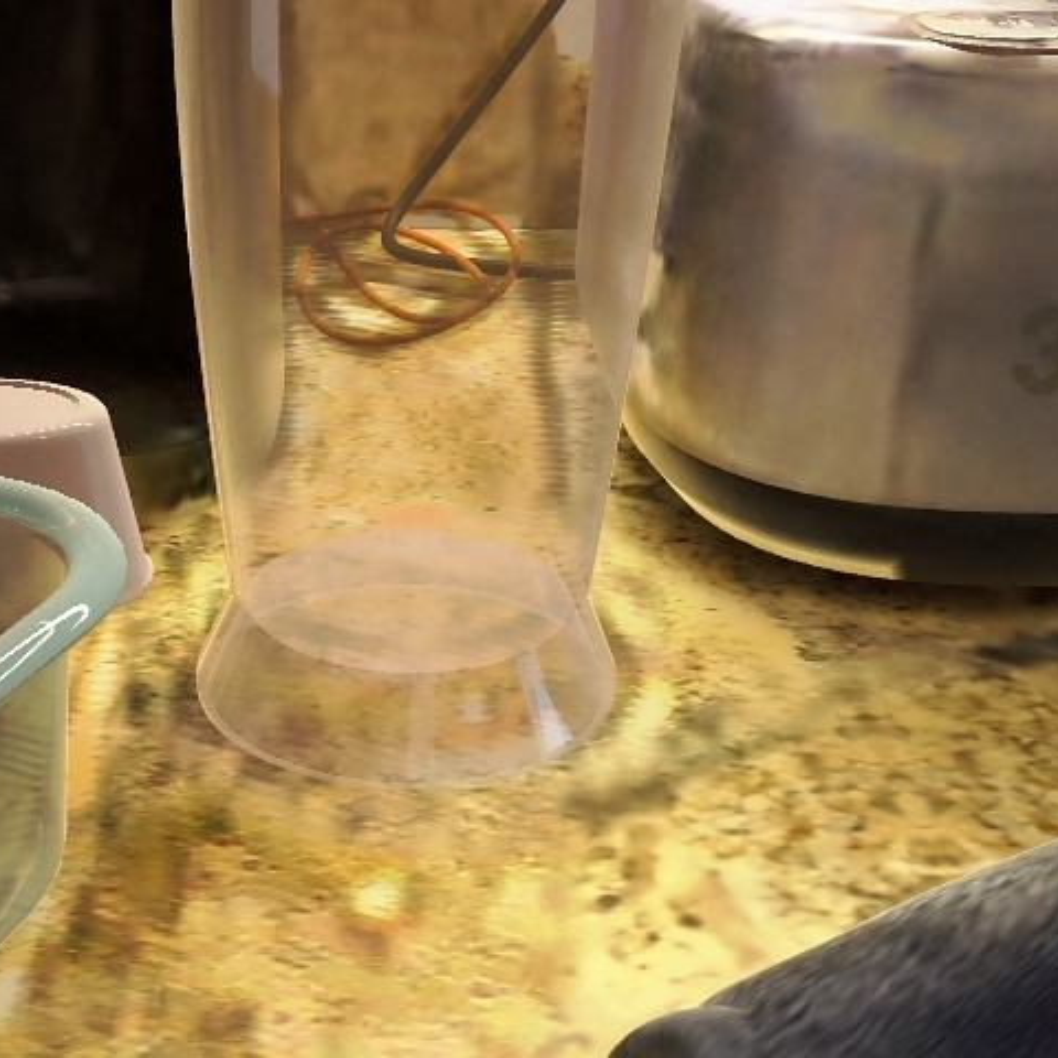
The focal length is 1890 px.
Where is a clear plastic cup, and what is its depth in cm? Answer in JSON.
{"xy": [369, 184], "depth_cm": 31.4}
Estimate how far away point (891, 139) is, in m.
0.391
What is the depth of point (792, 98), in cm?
40.0
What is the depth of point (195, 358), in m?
0.509
